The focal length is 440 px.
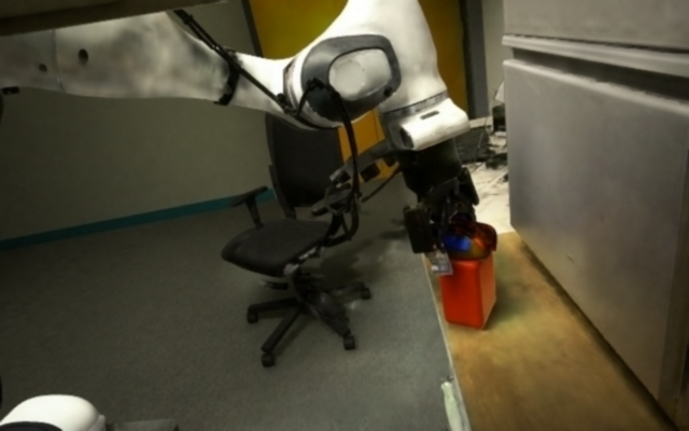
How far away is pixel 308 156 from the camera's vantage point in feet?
6.582

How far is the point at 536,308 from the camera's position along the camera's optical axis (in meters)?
0.619

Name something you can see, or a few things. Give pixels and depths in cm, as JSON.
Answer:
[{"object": "office chair", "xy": [291, 156], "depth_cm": 204.9}]

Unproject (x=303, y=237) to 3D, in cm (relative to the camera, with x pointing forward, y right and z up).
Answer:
(197.3, -18.4, -9.8)

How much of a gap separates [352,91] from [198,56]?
0.604 ft

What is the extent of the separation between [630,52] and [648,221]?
139mm

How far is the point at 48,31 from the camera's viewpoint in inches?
14.19

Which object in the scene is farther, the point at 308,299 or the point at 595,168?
the point at 308,299

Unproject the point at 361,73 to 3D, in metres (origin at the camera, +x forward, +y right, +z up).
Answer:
(0.457, 0.017, 0.146)

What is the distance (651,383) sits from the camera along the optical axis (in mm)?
410

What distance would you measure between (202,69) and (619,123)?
16.81 inches

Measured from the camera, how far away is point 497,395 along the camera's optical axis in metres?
0.500

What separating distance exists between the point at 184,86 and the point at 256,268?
1.394 metres

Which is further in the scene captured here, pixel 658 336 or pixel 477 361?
pixel 477 361

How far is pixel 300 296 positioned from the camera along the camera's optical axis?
2.099 meters

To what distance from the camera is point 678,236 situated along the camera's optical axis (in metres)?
0.338

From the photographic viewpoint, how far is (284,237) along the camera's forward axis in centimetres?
200.9

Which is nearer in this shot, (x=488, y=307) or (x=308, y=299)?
(x=488, y=307)
